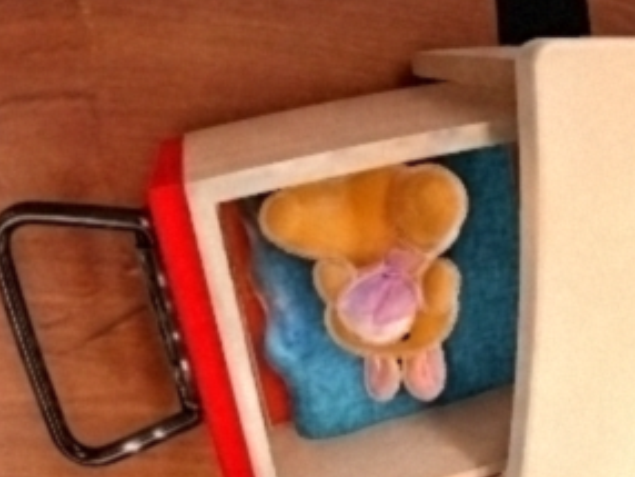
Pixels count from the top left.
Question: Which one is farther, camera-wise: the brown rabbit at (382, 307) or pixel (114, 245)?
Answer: pixel (114, 245)

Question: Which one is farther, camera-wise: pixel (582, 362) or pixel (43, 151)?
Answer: pixel (43, 151)

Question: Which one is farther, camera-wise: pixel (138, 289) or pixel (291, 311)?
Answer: pixel (138, 289)

